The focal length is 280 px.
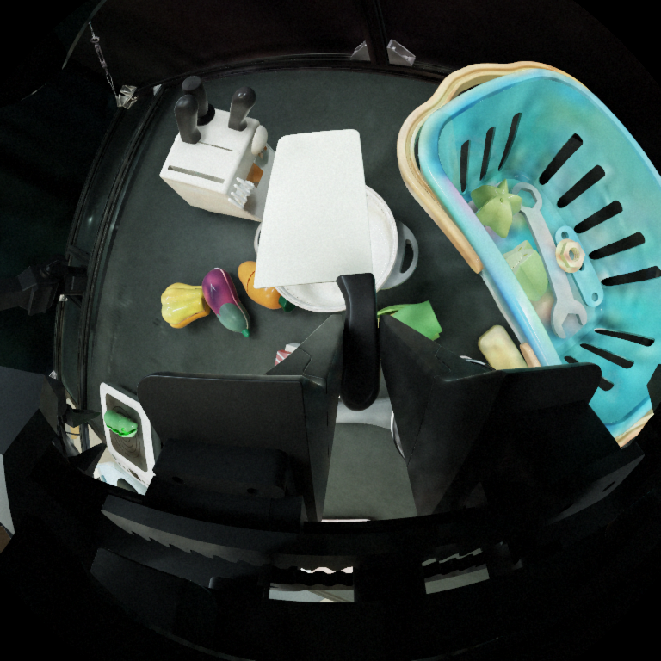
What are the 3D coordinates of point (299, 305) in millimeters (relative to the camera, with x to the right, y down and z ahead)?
(-25, -21, 231)

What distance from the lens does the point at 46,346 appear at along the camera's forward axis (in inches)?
17.79

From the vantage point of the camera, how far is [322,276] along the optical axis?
4.49 inches

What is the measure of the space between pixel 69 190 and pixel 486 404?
0.777m

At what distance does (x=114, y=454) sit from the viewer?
0.377 meters

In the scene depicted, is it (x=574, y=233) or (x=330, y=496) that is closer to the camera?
(x=574, y=233)

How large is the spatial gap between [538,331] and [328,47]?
41.1 centimetres

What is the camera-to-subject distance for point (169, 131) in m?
0.345

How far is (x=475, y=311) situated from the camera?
246 millimetres

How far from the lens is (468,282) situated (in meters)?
0.246

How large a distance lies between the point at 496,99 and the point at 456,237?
114 mm

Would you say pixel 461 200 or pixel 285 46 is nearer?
pixel 461 200

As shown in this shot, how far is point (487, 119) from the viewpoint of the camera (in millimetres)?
138

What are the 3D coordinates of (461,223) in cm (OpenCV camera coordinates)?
(6.9, -5.6, 13.0)

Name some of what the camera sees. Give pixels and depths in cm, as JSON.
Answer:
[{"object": "grey toy wrench", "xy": [571, 306], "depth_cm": 20.6}, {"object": "toy cleaver", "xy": [315, 203], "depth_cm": 11.5}, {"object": "green toy", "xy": [497, 200], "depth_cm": 20.1}, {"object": "beige toy nut", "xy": [559, 250], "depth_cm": 20.3}, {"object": "purple toy eggplant", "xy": [214, 283], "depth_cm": 28.2}, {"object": "black handled knife", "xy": [187, 101], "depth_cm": 12.4}]

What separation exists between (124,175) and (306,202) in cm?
51.4

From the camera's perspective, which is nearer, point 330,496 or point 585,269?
point 585,269

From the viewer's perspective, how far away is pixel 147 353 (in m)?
0.369
